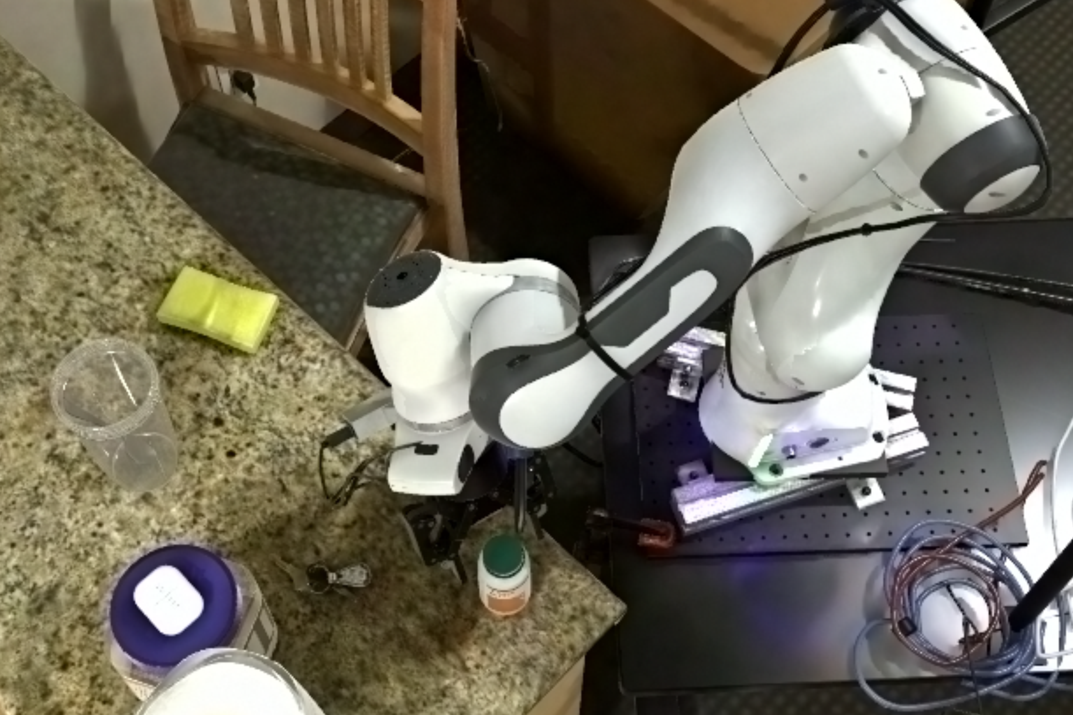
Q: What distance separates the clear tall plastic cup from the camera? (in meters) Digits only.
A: 1.47
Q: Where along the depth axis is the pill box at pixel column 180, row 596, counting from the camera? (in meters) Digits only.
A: 1.32
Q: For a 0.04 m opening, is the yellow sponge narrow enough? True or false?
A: False.
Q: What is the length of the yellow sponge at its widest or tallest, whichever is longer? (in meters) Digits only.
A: 0.12
